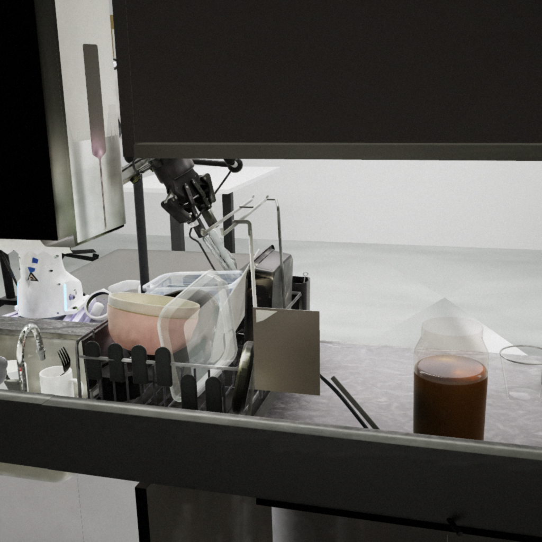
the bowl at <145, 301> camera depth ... 1.326 metres
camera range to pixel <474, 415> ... 1.102 metres
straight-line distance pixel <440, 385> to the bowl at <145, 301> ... 0.529 metres
